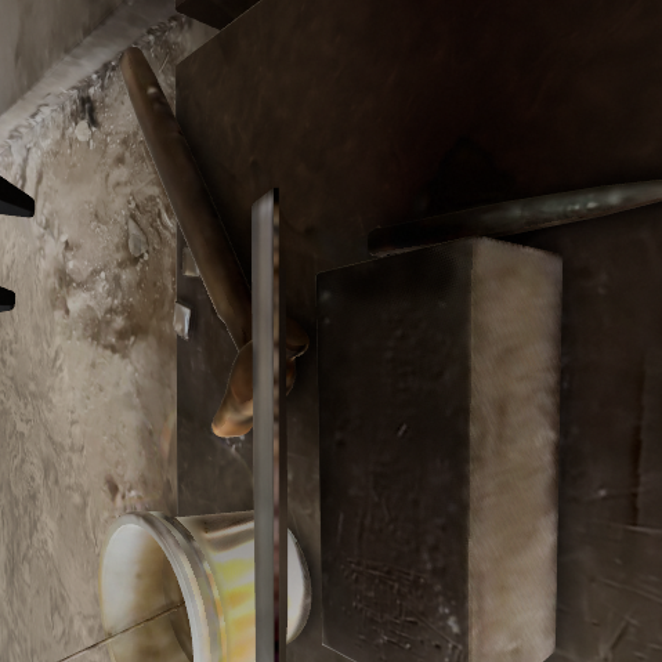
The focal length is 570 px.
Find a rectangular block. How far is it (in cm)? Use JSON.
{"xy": [412, 513], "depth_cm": 19.4}
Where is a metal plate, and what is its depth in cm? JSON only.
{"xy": [271, 565], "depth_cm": 8.7}
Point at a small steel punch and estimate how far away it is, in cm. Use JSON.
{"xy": [534, 216], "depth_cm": 21.3}
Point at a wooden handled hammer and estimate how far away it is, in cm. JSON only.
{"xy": [180, 180], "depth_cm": 37.3}
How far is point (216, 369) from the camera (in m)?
0.390
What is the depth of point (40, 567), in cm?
79.5
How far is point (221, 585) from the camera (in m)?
0.280
